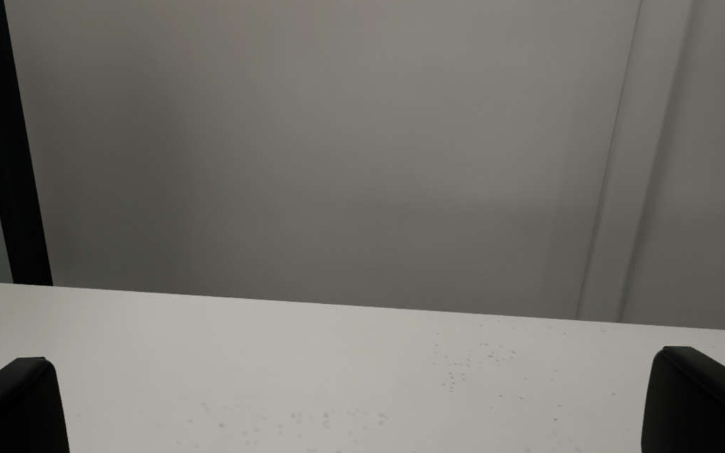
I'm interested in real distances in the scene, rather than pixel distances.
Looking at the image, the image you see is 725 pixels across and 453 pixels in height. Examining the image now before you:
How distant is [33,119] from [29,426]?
3.486 ft

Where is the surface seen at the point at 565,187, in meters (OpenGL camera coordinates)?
(0.290, 0.056, -1.082)

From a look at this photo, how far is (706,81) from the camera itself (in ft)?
3.294

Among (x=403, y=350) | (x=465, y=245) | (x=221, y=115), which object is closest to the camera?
(x=403, y=350)

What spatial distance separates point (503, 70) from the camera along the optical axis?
1.010 m

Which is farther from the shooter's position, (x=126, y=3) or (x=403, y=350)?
(x=126, y=3)

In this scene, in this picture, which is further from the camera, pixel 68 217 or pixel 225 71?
pixel 68 217

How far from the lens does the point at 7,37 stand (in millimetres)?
1020

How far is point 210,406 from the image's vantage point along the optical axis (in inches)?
21.87

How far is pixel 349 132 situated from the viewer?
3.475 feet

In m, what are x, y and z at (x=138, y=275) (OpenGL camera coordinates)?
(-0.345, -0.075, -1.181)

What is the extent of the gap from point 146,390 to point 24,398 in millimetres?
486

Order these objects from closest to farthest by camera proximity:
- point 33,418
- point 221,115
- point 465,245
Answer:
point 33,418 < point 221,115 < point 465,245

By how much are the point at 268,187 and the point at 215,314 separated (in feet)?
1.518

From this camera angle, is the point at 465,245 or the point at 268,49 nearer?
the point at 268,49

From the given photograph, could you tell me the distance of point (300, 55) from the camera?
1013mm

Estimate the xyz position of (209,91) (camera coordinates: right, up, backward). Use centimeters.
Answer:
(-20.9, 18.4, -104.2)

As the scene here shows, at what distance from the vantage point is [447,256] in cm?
114.2

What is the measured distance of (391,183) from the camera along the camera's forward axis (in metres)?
1.091

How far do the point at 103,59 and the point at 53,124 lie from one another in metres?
0.127

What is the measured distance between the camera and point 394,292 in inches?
46.24

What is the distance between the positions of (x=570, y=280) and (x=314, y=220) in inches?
15.70

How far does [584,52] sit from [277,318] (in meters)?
0.583
